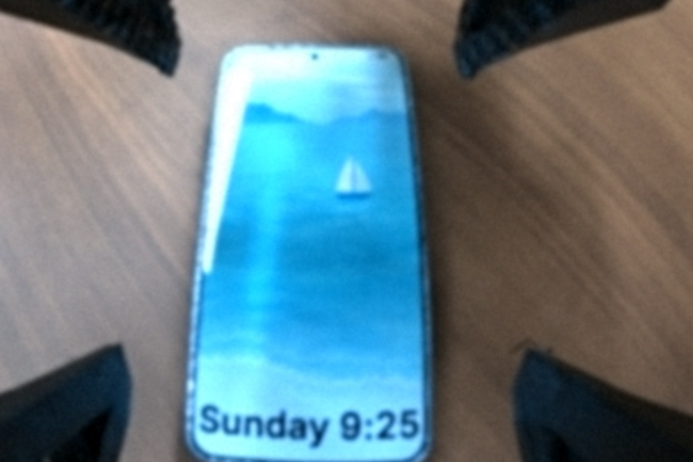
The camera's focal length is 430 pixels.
wrist cam: the phone at (270, 262) above or below the jaws' center line, how far
Reply in plain English.

Move 0.4 inches up.

Vertical offset of point (191, 196) w.r.t. gripper axis, end-effector frame. Reply in plain English.

Target offset 0.9 inches up.

With 2 inches more along my pointing direction, would I still be short of the phone at (270, 262)? Reply YES or NO.

NO

Which way, and how far, should the hand shift sideways to be centered on the phone at (270, 262)? Reply in plain English.

It comes to 0.6 inches to the left.

Approach-axis distance from fingertips to point (191, 196), please. Reply in plain English.

Close to 2.4 inches.

is point (475, 286) more right than the gripper fingers
Reply YES or NO.

YES

Lateral shift needed to align the end effector with point (191, 196)? Reply in plain English.

1.8 inches to the left to line up with point (191, 196).

Estimate the camera's range to point (475, 286). Reply in plain English.

Approximately 5.1 inches.

